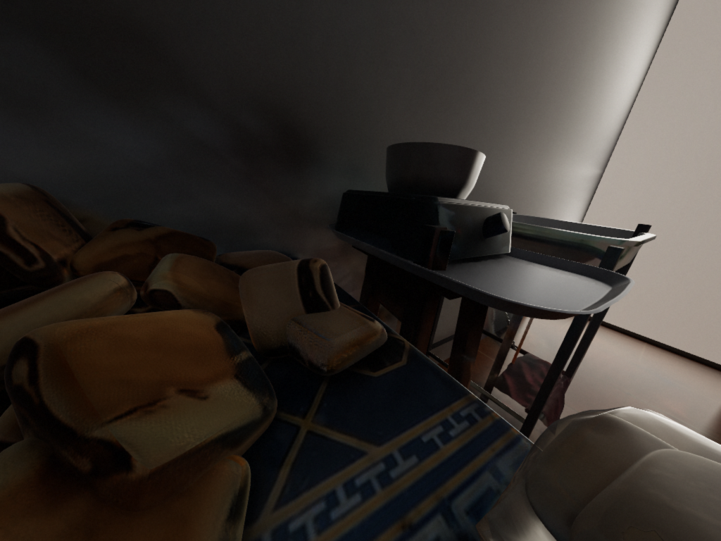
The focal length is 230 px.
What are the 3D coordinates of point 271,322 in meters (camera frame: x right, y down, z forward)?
(-0.087, 0.051, 0.225)

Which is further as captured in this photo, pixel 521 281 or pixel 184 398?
pixel 521 281

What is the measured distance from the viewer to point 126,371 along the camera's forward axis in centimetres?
13.3

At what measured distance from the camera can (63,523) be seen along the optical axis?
9.0 cm

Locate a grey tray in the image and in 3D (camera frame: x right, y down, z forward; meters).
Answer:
(519, 291), at (0.221, 0.030, 0.318)

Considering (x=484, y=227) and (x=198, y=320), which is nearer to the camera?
(x=198, y=320)

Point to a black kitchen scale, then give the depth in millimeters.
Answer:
(379, 219), 439 millimeters

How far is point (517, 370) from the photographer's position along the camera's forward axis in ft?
3.23

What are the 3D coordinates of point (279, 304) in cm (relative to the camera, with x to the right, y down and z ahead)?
(-8.1, 3.4, 22.8)

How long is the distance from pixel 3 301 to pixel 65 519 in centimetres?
24.0

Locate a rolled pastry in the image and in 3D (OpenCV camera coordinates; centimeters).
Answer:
(142, 408), at (-11.6, 7.4, 12.3)

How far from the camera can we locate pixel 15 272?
20.8 centimetres

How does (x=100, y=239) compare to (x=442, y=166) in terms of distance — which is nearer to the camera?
(x=100, y=239)

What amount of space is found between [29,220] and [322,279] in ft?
0.93

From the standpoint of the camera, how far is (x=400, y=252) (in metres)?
0.39

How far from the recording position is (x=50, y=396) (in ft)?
0.37

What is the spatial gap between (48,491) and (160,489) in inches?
1.54

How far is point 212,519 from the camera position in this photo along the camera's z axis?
0.372 feet

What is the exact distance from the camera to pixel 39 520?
0.289 feet

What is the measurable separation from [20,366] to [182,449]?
0.305ft
